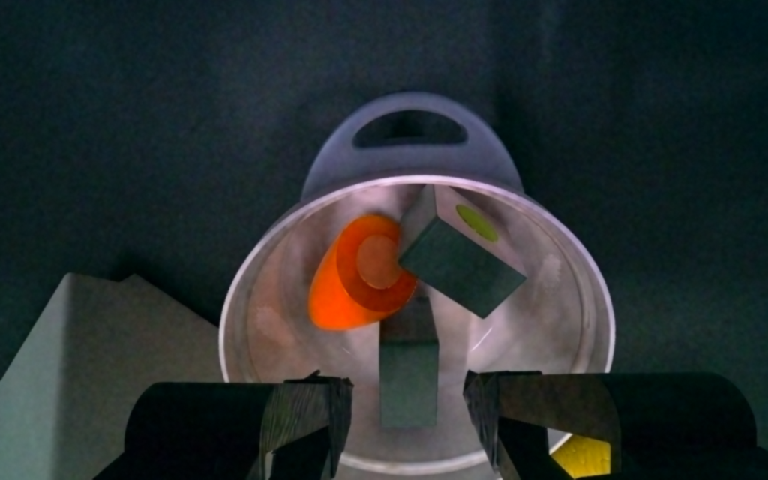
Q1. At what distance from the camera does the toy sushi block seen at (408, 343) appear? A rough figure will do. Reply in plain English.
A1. It's roughly 6 inches from the lens.

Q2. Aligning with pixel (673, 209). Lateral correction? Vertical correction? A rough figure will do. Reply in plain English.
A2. I'd say 4 inches right and 2 inches up.

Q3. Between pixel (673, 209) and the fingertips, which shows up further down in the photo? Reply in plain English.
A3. In the photo, the fingertips appear further down.

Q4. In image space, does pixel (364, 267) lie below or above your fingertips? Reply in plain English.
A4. Pixel (364, 267) appears above the fingertips in the shot.

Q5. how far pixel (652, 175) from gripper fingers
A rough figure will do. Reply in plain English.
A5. About 5 inches straight-line.

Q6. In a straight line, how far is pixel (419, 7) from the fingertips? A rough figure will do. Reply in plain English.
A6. 5 inches in a straight line.

